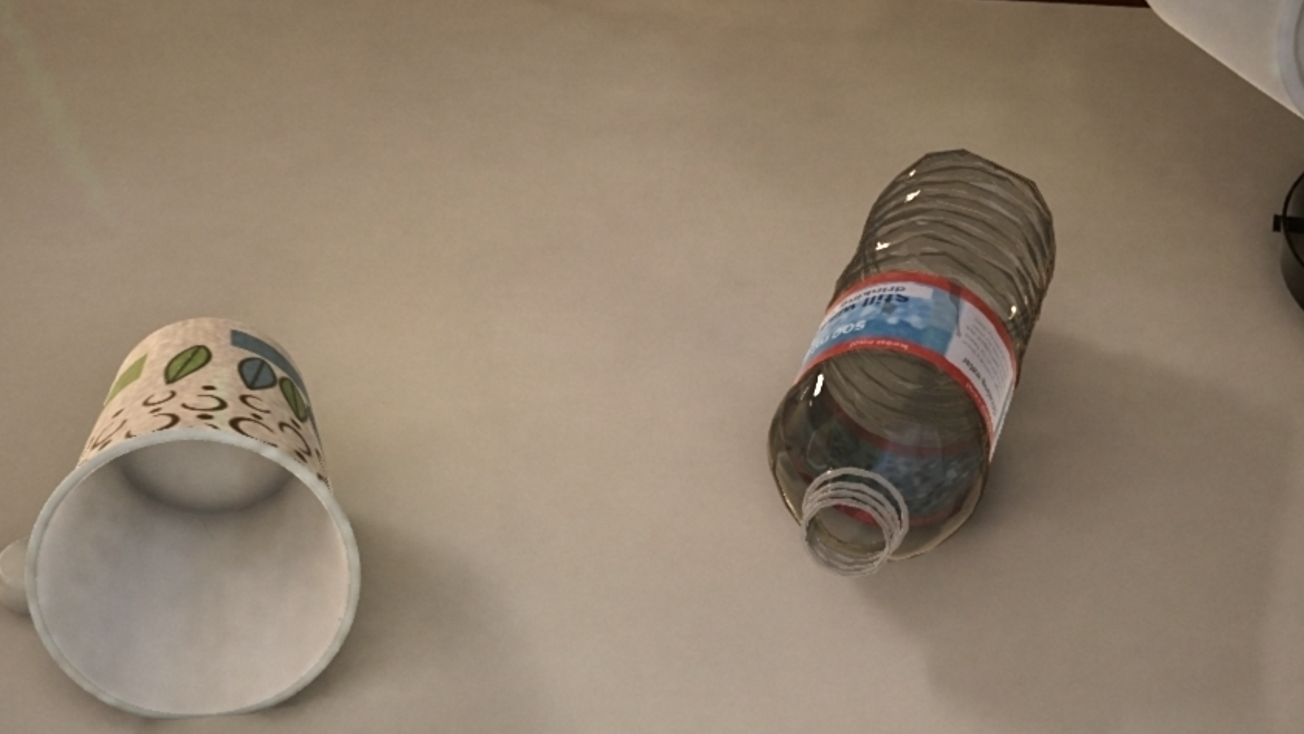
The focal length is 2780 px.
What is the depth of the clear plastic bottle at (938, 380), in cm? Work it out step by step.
Real size ~ 6.1 cm
Endpoints: (821, 325), (1006, 412)
Apparent size = sqrt((1006 - 821)**2 + (412 - 325)**2) = 204 px
Distance from the camera = focal length * real size / apparent size = 2780 * 6.1 / 204 = 83.1 cm
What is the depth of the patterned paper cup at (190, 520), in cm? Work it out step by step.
Real size ~ 8.4 cm
Endpoints: (79, 459), (354, 611)
Apparent size = sqrt((354 - 79)**2 + (611 - 459)**2) = 314 px
Distance from the camera = focal length * real size / apparent size = 2780 * 8.4 / 314 = 74.4 cm
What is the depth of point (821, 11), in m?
1.173
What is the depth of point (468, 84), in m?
1.110
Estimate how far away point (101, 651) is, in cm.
76.1
